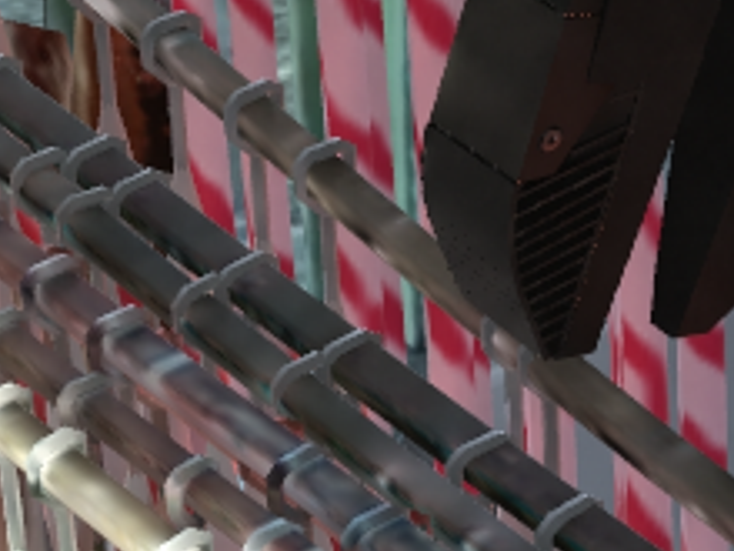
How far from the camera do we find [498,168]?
797mm

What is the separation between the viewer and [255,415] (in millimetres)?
844

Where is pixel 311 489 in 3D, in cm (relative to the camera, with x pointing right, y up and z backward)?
(-1.0, -3.9, -82.4)

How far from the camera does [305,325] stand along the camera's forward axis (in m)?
0.879

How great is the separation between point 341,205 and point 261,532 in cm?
10.8

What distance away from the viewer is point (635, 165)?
0.814m

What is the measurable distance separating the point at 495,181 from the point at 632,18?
3.8cm

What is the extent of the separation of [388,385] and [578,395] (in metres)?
0.038

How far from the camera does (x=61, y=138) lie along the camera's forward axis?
3.073ft

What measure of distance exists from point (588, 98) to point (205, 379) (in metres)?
0.105

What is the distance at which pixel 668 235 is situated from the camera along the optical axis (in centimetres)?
85.1

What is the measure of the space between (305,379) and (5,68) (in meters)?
0.129

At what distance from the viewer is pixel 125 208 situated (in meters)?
0.918

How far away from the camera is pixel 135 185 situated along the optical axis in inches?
36.23

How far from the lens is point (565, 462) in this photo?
1229 millimetres

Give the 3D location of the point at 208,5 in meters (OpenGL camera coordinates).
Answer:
(-0.045, 0.078, -1.298)

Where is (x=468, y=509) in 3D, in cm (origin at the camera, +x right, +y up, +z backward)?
(1.9, -4.3, -83.2)
